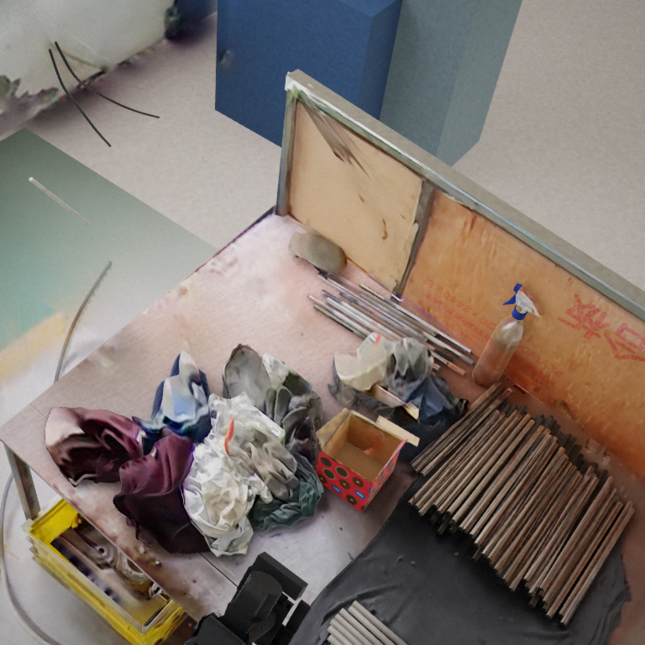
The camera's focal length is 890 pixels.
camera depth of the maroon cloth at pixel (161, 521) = 185 cm
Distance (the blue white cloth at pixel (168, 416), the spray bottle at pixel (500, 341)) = 79 cm
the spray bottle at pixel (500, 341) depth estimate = 210 cm
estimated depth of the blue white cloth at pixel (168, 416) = 195 cm
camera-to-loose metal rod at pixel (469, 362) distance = 226 cm
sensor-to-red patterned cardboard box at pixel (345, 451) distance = 206 cm
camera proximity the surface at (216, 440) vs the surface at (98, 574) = the surface at (216, 440)
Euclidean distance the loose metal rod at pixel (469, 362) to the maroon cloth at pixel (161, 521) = 87 cm
